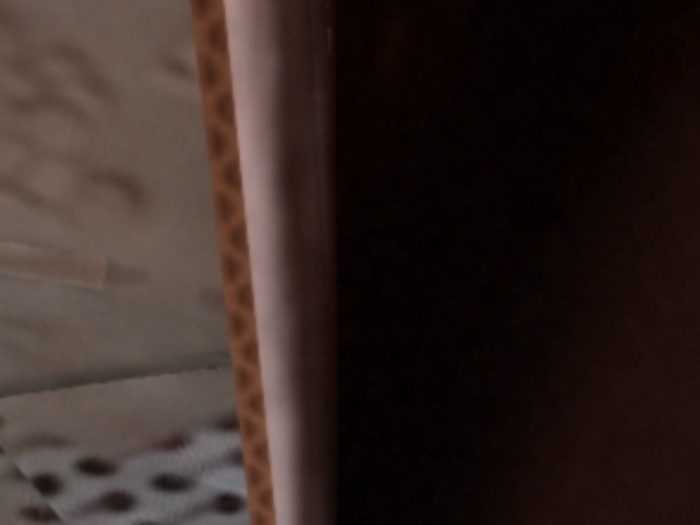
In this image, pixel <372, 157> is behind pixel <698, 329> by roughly 13.1 cm.
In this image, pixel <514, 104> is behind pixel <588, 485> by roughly 6.2 cm.
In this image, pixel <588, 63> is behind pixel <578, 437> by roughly 3.6 cm.
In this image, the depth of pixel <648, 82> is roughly 22.5 cm.
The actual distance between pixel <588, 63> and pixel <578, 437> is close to 6.7 cm.
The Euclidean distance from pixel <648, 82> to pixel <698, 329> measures 4.6 cm.
